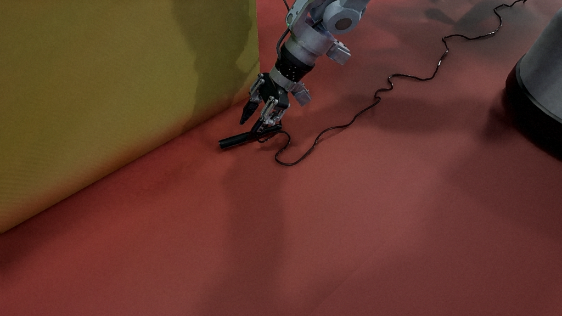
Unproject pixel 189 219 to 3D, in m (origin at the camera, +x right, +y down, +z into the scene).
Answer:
(-0.171, 0.115, 0.607)

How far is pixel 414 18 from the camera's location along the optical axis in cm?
101.5

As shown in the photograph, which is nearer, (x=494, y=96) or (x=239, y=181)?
(x=239, y=181)

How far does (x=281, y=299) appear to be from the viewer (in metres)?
0.526

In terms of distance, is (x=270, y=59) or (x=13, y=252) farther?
(x=270, y=59)

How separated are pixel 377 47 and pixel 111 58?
27.35 inches

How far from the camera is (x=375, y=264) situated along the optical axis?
561mm

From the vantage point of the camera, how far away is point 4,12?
397 millimetres

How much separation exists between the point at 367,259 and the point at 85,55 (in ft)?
1.828

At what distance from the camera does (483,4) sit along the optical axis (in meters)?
1.068

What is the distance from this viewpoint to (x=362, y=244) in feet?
1.908

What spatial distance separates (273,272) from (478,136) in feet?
1.785

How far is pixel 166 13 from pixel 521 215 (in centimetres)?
73.2

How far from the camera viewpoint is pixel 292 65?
1.845 feet

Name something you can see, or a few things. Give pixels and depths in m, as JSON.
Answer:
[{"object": "black handle", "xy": [242, 139], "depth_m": 0.702}]

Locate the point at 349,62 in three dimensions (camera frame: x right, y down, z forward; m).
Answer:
(0.185, -0.257, 0.884)

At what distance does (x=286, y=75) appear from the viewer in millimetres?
579

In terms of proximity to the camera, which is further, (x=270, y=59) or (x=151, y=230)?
(x=270, y=59)
